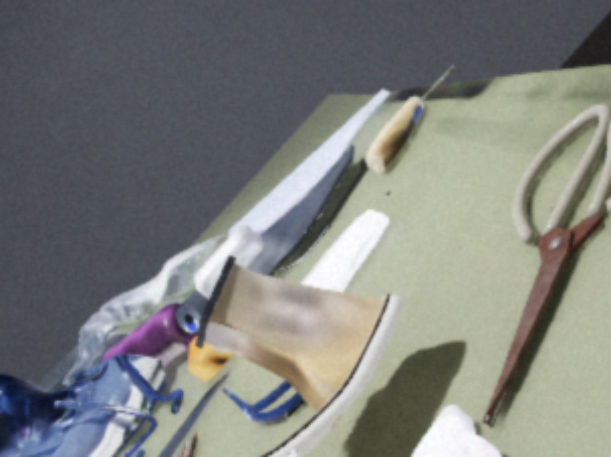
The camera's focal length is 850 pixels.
Question: please estimate depth for the wooden tool handle at (384, 158)
Answer: Approximately 72.3 cm

Question: Give me the range from the camera to the large scissors at (559, 238).
Answer: Approximately 37.6 cm

Question: Estimate depth: the white sheet at (351, 256).
Answer: Approximately 60.6 cm

